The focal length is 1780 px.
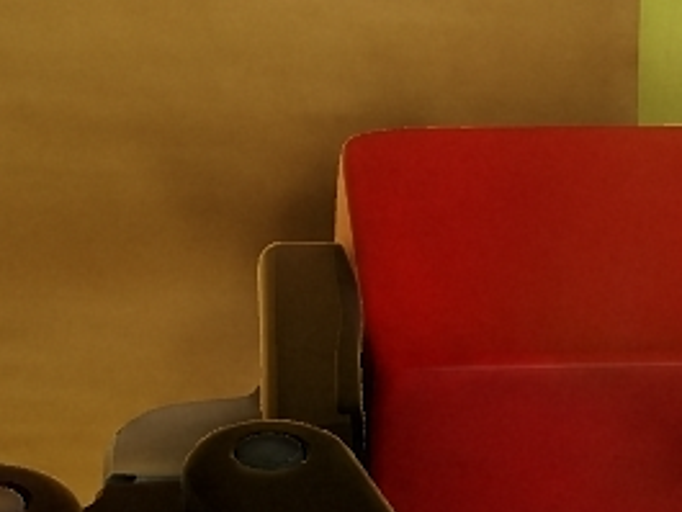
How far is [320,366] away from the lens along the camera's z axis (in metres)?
0.14

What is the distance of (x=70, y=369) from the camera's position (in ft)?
0.65

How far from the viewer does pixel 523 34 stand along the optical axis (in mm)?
185

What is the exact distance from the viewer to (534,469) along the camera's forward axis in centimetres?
14.6

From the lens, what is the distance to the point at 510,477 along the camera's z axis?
146 millimetres

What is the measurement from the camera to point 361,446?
5.07 inches

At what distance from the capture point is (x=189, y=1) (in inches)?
7.15

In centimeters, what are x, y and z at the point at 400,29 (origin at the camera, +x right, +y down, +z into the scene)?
(0.6, -2.3, 18.4)

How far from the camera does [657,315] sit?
0.15m

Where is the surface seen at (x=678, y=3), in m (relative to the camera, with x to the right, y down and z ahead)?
(0.035, -0.026, 0.185)

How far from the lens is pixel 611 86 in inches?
7.40

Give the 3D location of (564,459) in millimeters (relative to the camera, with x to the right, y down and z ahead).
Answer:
(18, 17, 146)
